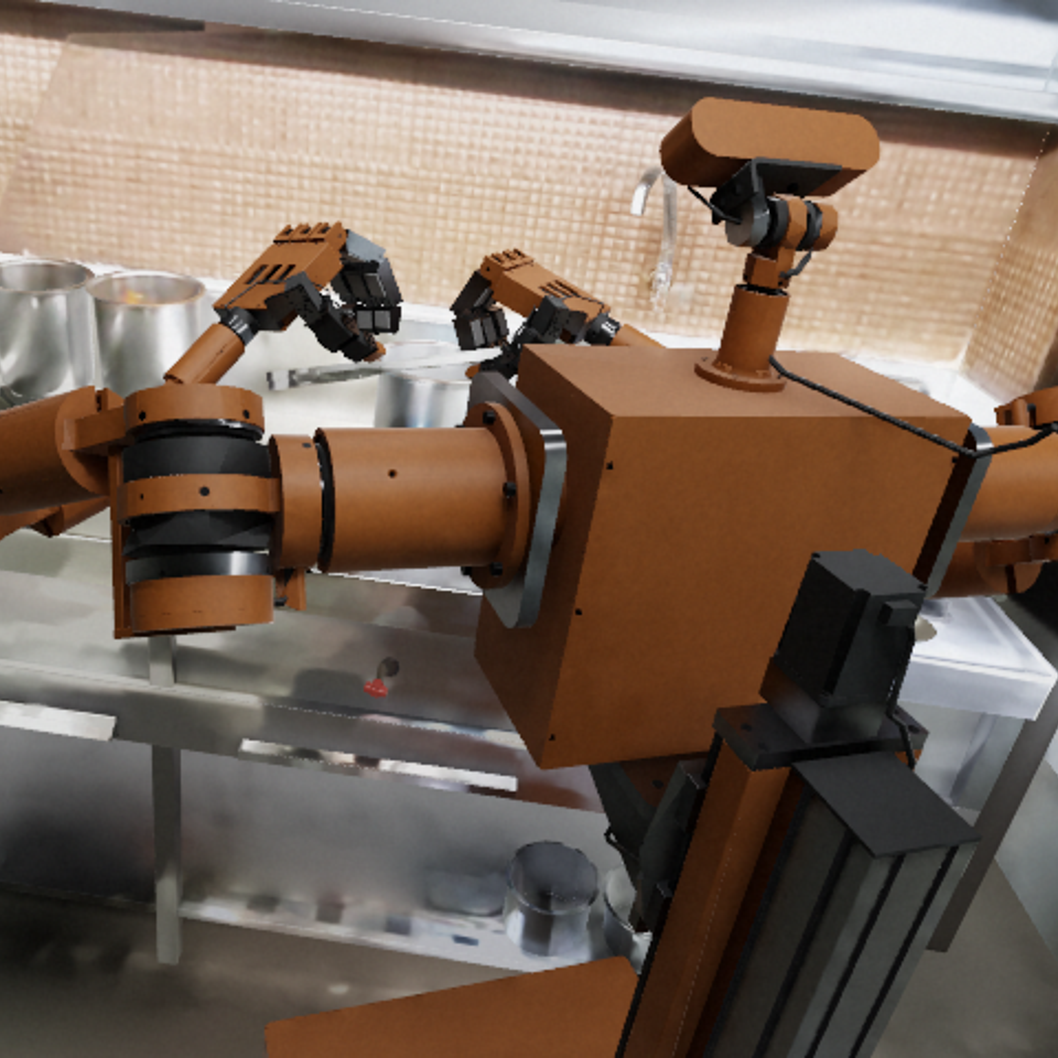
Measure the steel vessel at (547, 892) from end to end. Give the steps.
Real size: about 19.8 cm
Opposite edges: (528, 951), (564, 844)
Apparent size = sqrt((564 - 528)^2 + (951 - 844)^2) = 113 px
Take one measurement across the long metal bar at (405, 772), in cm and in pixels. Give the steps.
Real size: about 43.8 cm
Opposite edges: (238, 748), (515, 788)
Apparent size = sqrt((515 - 238)^2 + (788 - 748)^2) = 280 px
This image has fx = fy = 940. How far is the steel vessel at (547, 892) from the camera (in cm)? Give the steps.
Depth = focal length * real size / apparent size = 940 * 19.8 / 113 = 164.7 cm
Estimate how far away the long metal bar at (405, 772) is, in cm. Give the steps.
Depth = focal length * real size / apparent size = 940 * 43.8 / 280 = 147.0 cm
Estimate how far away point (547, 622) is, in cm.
70.9
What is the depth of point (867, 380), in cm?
75.0
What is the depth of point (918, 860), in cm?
56.0
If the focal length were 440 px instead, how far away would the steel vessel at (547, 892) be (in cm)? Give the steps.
Depth = focal length * real size / apparent size = 440 * 19.8 / 113 = 77.1 cm
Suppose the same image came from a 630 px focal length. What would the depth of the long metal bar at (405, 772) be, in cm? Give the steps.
Depth = focal length * real size / apparent size = 630 * 43.8 / 280 = 98.5 cm
